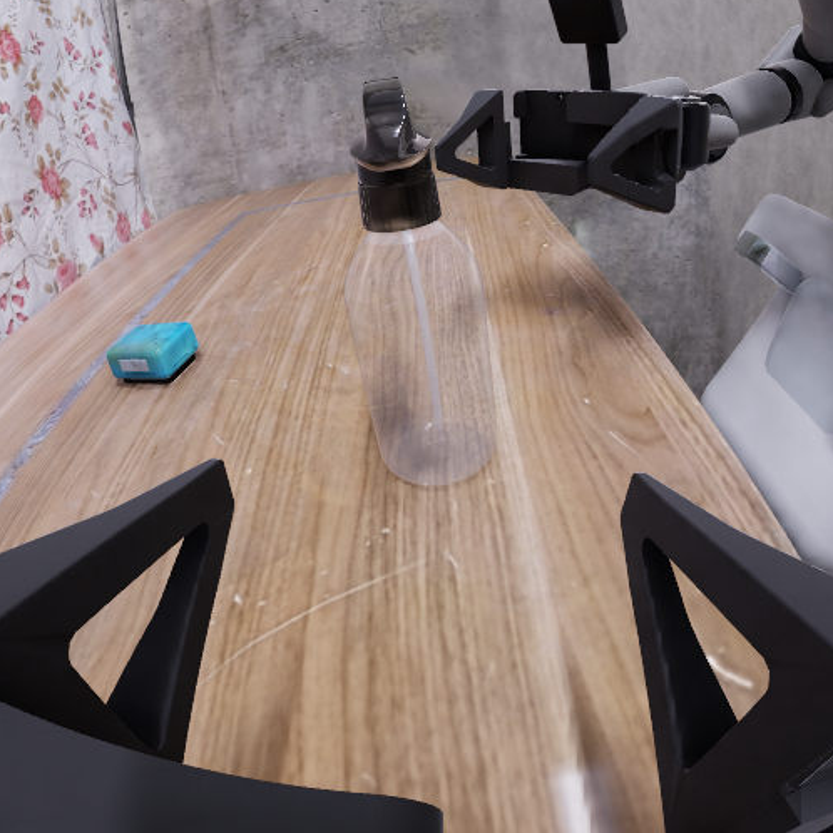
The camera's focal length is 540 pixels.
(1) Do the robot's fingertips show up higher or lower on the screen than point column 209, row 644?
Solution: Higher.
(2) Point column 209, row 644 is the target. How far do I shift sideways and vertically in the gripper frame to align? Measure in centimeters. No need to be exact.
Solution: Left 10 cm and down 11 cm.
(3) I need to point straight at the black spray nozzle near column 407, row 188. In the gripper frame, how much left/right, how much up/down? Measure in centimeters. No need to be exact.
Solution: Left 1 cm and up 4 cm.
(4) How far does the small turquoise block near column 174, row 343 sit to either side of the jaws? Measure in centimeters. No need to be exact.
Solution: Left 21 cm.
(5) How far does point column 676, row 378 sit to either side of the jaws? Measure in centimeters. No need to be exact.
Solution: Right 14 cm.
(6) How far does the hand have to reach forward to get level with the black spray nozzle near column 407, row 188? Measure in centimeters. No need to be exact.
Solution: 11 cm.
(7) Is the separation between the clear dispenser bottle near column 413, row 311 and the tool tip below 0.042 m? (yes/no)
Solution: No.
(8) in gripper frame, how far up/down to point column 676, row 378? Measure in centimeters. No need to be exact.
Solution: Down 8 cm.
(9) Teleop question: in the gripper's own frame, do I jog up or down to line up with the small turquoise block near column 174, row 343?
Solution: Down.
